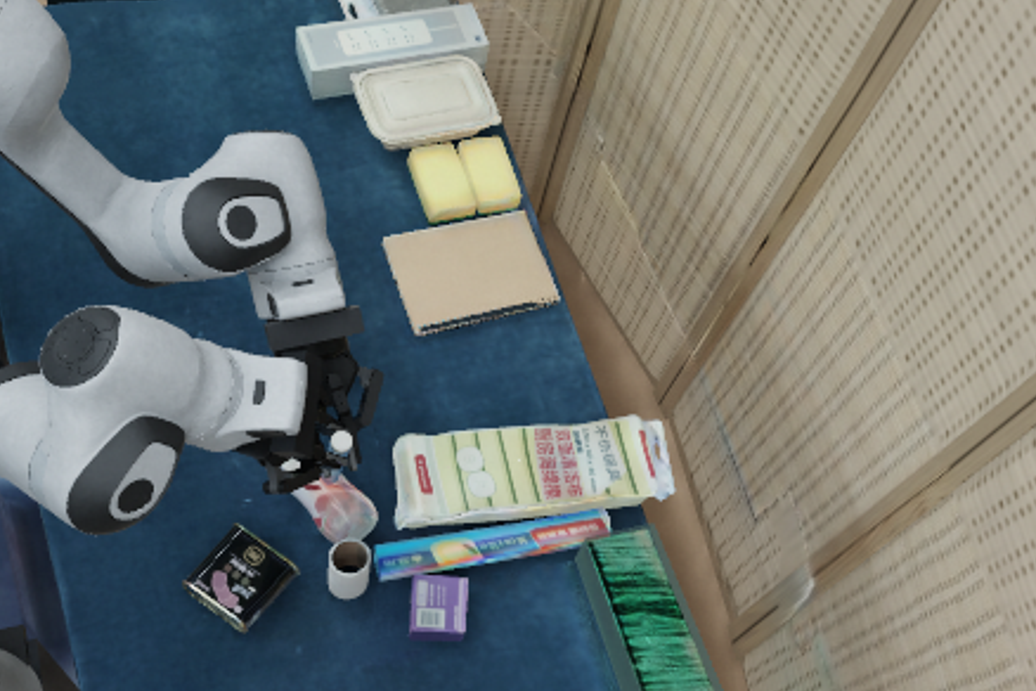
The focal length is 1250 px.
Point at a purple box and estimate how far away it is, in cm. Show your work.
Location: (448, 618)
Edges: (438, 575), (438, 640)
Apparent span = 640 - 575 = 65 px
True span ≈ 7.9 cm
Distance from the camera = focal length * true span / apparent span = 1250 * 7.9 / 65 = 151.9 cm
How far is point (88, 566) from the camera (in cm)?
147.3
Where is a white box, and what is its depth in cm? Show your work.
Location: (464, 29)
Edges: (300, 64), (487, 37)
Apparent span = sqrt((487 - 300)^2 + (64 - 37)^2) = 189 px
True span ≈ 26.7 cm
Distance from the camera = focal length * true span / apparent span = 1250 * 26.7 / 189 = 176.6 cm
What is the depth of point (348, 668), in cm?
149.7
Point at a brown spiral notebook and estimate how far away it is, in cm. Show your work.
Location: (474, 287)
Edges: (397, 288), (541, 254)
Apparent span = sqrt((541 - 397)^2 + (288 - 254)^2) = 148 px
True span ≈ 20.9 cm
Distance from the camera = focal length * true span / apparent span = 1250 * 20.9 / 148 = 176.5 cm
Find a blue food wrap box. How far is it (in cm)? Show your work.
Location: (417, 562)
Edges: (376, 563), (609, 524)
Apparent span = sqrt((609 - 376)^2 + (563 - 524)^2) = 236 px
True span ≈ 29.4 cm
Distance from the camera = focal length * true span / apparent span = 1250 * 29.4 / 236 = 155.7 cm
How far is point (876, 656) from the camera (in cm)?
185.4
